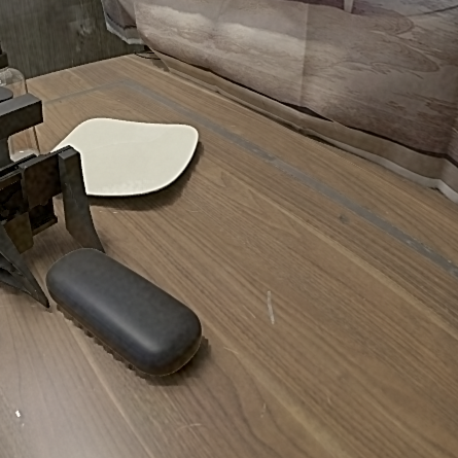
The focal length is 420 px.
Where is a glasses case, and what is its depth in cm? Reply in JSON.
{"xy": [161, 322], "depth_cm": 32.5}
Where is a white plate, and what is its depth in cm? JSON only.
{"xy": [135, 162], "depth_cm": 59.6}
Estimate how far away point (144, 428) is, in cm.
28.8
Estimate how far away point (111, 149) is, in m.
0.629
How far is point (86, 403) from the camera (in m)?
0.305
